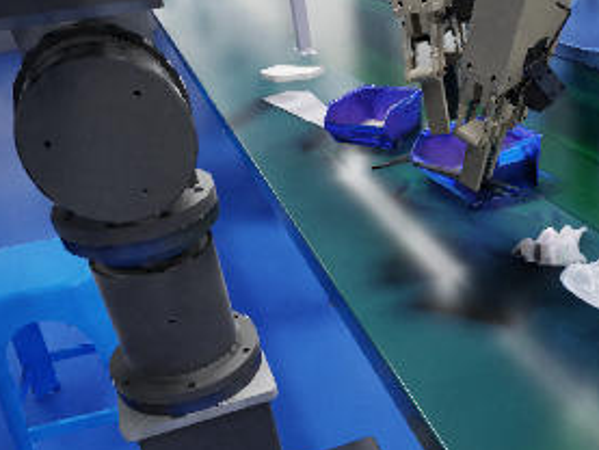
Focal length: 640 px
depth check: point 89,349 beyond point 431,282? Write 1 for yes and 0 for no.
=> 1
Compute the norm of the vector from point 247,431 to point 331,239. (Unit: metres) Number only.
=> 0.242
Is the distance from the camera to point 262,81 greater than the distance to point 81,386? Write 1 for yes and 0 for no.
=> 0
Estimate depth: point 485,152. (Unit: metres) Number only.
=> 0.578
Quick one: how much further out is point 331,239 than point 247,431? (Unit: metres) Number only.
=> 0.144
